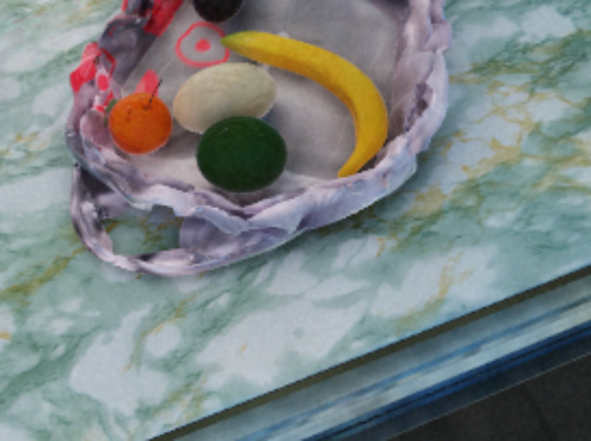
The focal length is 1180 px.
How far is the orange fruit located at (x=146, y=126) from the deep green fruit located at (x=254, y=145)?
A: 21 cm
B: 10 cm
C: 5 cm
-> B: 10 cm
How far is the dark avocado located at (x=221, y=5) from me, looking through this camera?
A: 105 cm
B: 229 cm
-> A: 105 cm
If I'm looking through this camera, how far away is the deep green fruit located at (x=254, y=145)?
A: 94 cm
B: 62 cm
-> A: 94 cm
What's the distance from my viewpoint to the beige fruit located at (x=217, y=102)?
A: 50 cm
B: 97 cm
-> B: 97 cm
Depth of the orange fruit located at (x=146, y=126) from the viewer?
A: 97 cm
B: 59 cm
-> A: 97 cm
